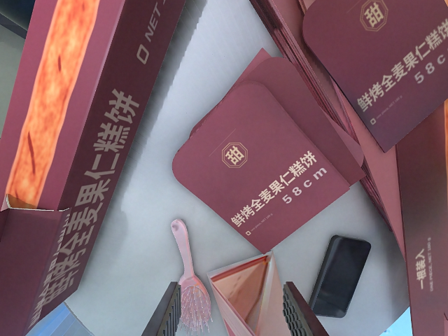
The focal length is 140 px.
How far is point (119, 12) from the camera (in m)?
0.107
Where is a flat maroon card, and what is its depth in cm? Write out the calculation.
Location: (274, 71)
Edges: (257, 65), (354, 157)
Span in the image = sqrt((354 - 257)^2 + (157 - 65)^2) = 134 px
True span: about 16.7 cm
Depth = focal length * true span / span in the image = 140 * 16.7 / 134 = 17.4 cm
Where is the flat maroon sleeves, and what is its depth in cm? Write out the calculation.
Location: (270, 194)
Edges: (207, 116), (300, 226)
Span in the image = sqrt((300 - 207)^2 + (226 - 116)^2) = 144 px
True span: about 19.8 cm
Depth = focal length * true span / span in the image = 140 * 19.8 / 144 = 19.2 cm
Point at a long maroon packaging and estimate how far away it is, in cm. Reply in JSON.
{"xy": [380, 166], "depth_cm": 19.3}
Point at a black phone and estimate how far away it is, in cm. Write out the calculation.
Location: (340, 261)
Edges: (325, 316), (352, 238)
Span in the image = sqrt((352 - 325)^2 + (316 - 238)^2) = 83 px
True span: about 14.7 cm
Depth = focal length * true span / span in the image = 140 * 14.7 / 83 = 24.8 cm
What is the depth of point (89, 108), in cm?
11.7
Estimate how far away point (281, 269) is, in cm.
24.0
